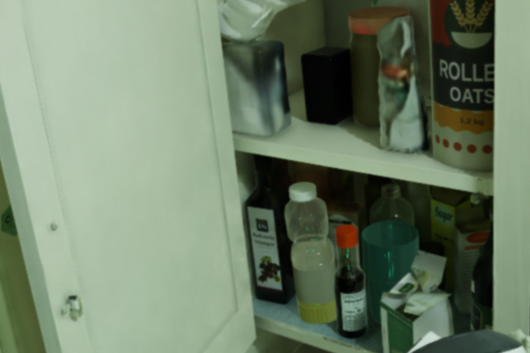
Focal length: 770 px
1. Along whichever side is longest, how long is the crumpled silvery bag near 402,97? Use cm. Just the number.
16.5
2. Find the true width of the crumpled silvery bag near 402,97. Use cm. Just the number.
5.4
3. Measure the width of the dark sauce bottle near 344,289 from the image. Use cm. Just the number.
4.4
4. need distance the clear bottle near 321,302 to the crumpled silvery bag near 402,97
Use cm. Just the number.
36.7
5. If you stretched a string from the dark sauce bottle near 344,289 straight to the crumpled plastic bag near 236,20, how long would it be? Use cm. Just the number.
40.9
